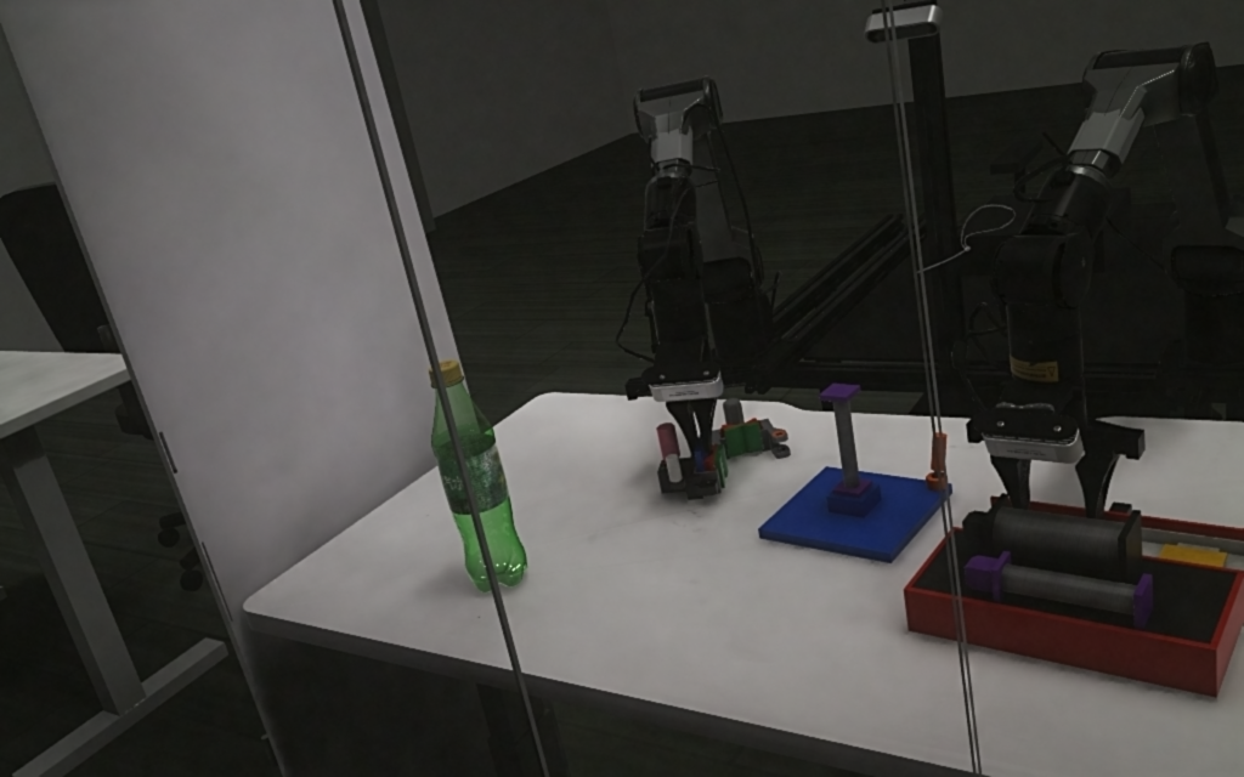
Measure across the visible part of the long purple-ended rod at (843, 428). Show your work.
Actual size ≈ 11.5 cm
Opposite edges: (838, 383), (852, 496)
Size in the image = √((852 − 838)² + (496 − 383)²) = 114 px
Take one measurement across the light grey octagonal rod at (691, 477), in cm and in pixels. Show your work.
Actual size ≈ 7.3 cm
Opposite edges: (658, 475), (720, 479)
Size in the image = √((720 − 658)² + (479 − 475)²) = 62 px
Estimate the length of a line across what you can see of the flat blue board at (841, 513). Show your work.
Actual size ≈ 15.3 cm
Opposite edges: (778, 510), (930, 518)
Size in the image = √((930 − 778)² + (518 − 510)²) = 152 px
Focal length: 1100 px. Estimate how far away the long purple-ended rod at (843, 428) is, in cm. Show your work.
Depth = focal length × actual size / size in the image = 1100 × 11.5 / 114 = 111.0 cm
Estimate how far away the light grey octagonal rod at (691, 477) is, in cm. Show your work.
Depth = focal length × actual size / size in the image = 1100 × 7.3 / 62 = 129.5 cm
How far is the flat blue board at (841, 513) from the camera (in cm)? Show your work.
Depth = focal length × actual size / size in the image = 1100 × 15.3 / 152 = 110.7 cm
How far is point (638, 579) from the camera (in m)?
1.096
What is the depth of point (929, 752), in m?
0.792
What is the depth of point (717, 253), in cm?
149.3
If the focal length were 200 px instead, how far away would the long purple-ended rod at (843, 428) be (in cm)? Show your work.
Depth = focal length × actual size / size in the image = 200 × 11.5 / 114 = 20.2 cm
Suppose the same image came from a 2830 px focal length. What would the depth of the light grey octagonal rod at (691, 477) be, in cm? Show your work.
Depth = focal length × actual size / size in the image = 2830 × 7.3 / 62 = 333.2 cm
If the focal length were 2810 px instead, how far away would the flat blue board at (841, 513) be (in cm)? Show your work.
Depth = focal length × actual size / size in the image = 2810 × 15.3 / 152 = 282.8 cm
